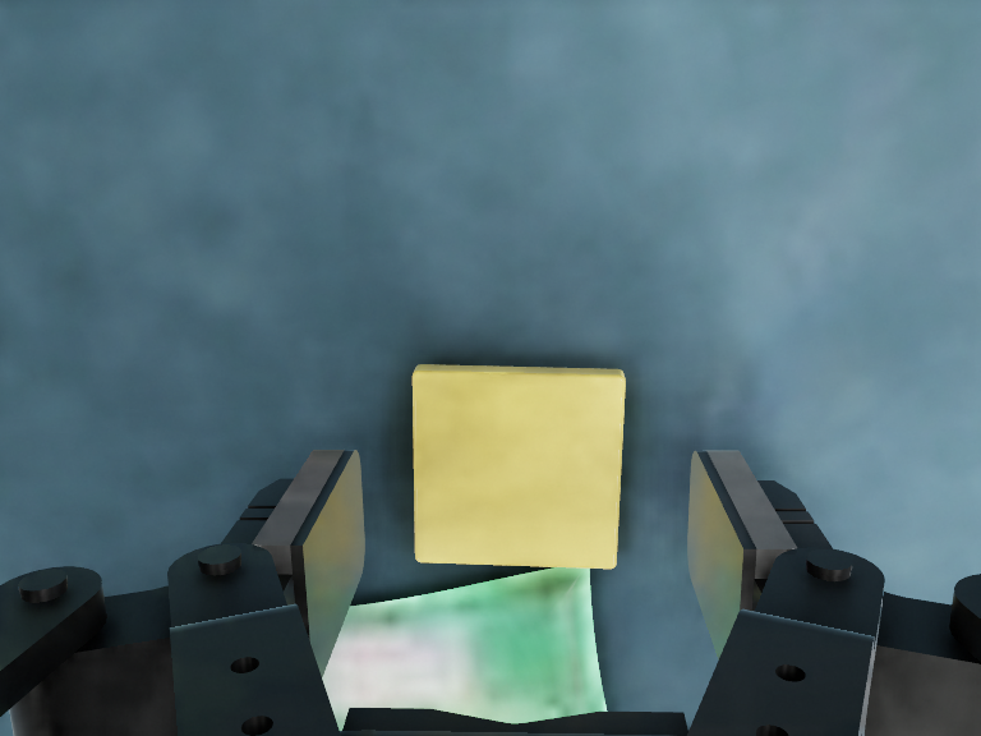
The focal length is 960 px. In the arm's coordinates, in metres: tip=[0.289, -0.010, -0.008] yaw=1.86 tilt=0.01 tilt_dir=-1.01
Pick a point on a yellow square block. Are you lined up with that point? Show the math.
Yellow square block: pixel (475, 502)
Going straight down, the gripper lands at: (525, 486)
Gap right in the image ~ -0.008 m
Gap up in the image ~ -0.004 m
Image right, in the arm's axes = (cos(yaw), sin(yaw)) = (cos(1.86), sin(1.86)) = (-0.285, 0.958)
Image up, in the arm's axes = (-sin(yaw), cos(yaw)) = (-0.958, -0.285)
Move = gap right * image right + gap up * image up = -0.008 * (-0.285, 0.958) + (-0.004) * (-0.958, -0.285) = (0.006, -0.007) m
Goal = tip + move = (0.289, -0.010) + (0.006, -0.007) = (0.295, -0.017) m
Distance to move = sqrt(0.006**2 + (-0.007)**2) = 0.009 m
Lined up (within 0.02 m)? 0.009 < 0.02, so yes
